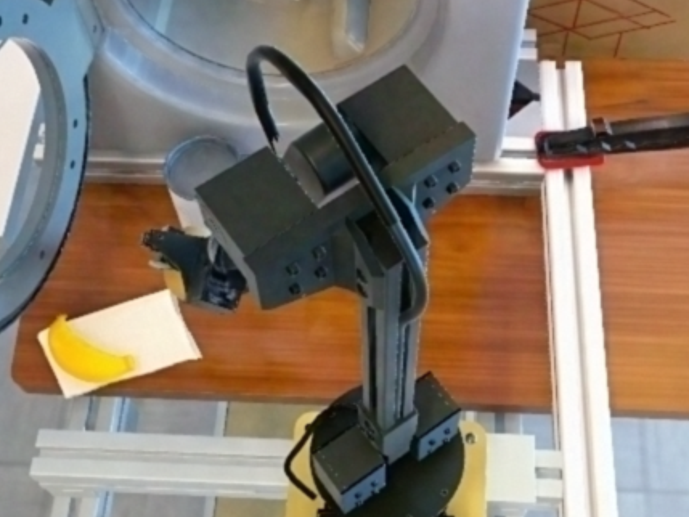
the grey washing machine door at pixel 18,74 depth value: 69.9 cm.
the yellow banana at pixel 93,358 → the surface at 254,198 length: 48.0 cm.
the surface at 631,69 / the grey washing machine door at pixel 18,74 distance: 57.8 cm.
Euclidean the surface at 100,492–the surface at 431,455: 31.3 cm.
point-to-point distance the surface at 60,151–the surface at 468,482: 39.1 cm.
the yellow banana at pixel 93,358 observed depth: 82.8 cm.
